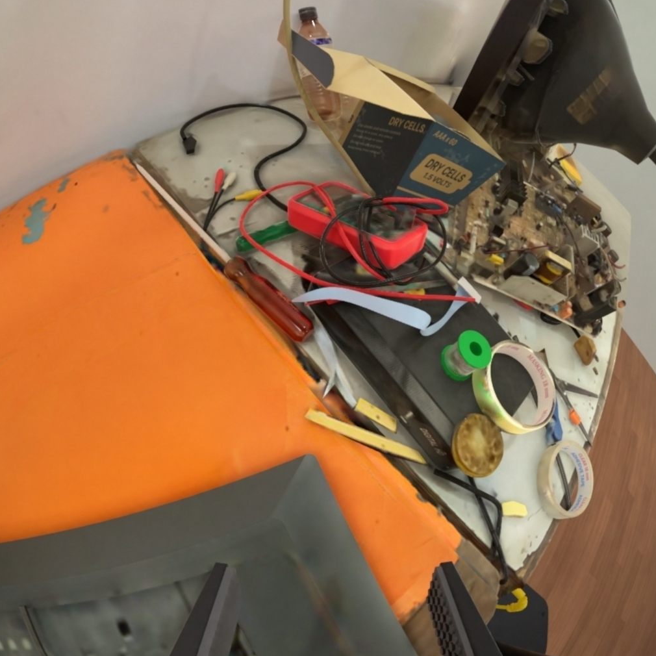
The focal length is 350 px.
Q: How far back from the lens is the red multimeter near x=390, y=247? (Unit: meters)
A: 0.286 m.
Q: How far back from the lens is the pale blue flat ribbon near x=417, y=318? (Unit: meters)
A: 0.226 m.
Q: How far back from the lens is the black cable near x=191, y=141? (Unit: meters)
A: 0.403 m.
